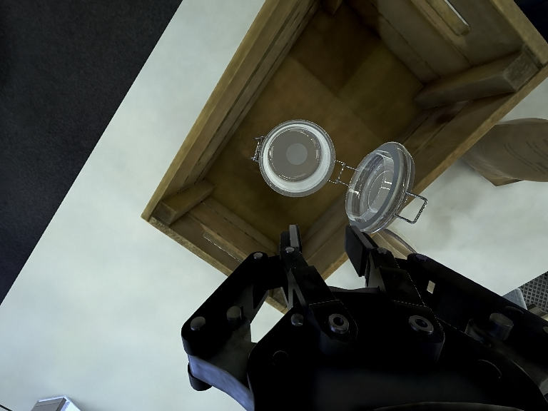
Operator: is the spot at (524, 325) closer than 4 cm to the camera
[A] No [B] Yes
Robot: A
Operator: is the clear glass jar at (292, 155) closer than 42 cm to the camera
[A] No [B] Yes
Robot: B
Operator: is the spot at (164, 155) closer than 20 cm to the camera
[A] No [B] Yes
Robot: A
